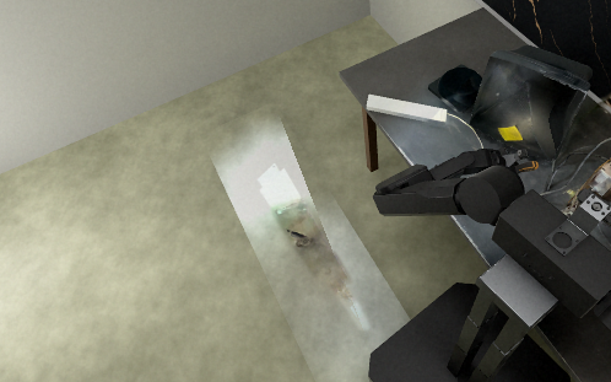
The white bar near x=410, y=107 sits 1.9 m from the camera.
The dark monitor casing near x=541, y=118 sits 1.8 m from the camera.
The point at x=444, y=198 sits 1.2 m from the camera.
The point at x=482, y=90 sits 1.7 m from the camera.
